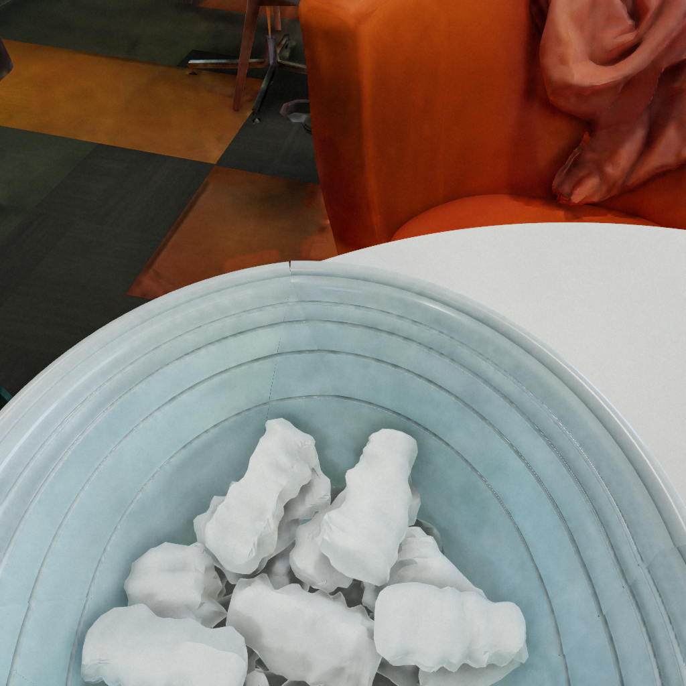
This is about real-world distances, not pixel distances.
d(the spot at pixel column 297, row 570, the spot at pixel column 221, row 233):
1.47 meters
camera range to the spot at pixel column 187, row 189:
1.59 meters
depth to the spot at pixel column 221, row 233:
1.47 meters
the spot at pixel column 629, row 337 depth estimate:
0.32 meters
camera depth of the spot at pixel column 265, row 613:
0.08 meters
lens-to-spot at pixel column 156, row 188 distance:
1.59 meters
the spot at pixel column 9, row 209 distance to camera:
1.50 meters
